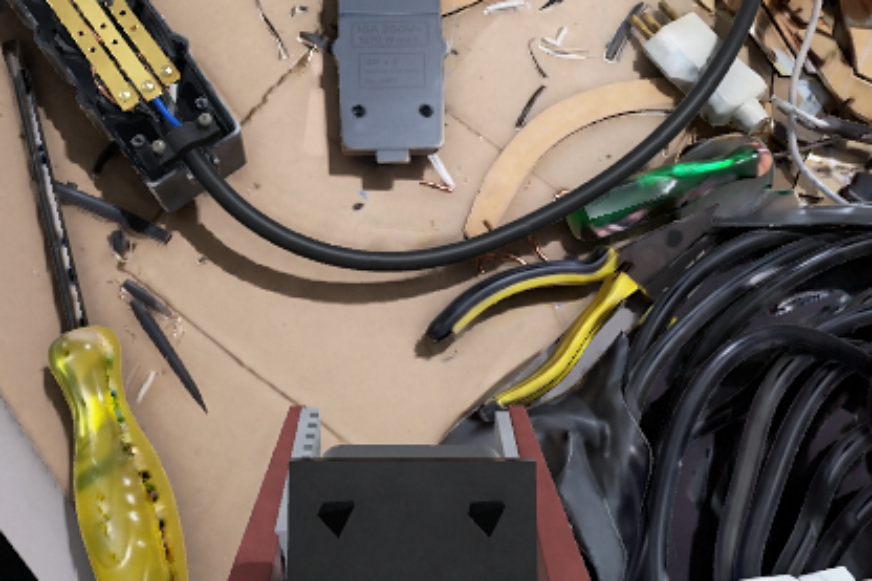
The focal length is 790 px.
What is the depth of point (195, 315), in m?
0.329
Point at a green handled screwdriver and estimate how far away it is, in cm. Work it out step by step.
Pixel: (671, 181)
Endpoints: (568, 223), (771, 153)
Span in the image = √((771 - 568)² + (223 - 153)²) = 215 px
True span ≈ 9.8 cm
Depth = focal length × true span / span in the image = 790 × 9.8 / 215 = 36.0 cm
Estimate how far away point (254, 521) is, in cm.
14.3
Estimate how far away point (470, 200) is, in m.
0.356
